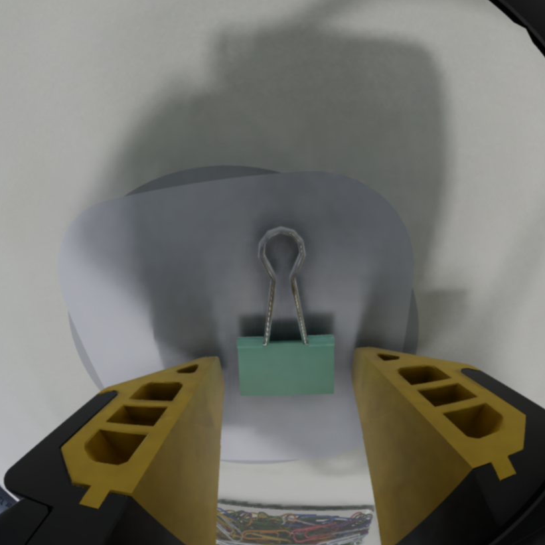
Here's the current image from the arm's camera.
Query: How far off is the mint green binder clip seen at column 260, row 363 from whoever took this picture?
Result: It's 0.087 m away.
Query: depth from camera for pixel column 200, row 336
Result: Its depth is about 0.094 m.
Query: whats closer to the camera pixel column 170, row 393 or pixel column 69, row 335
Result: The nearer one is pixel column 170, row 393.
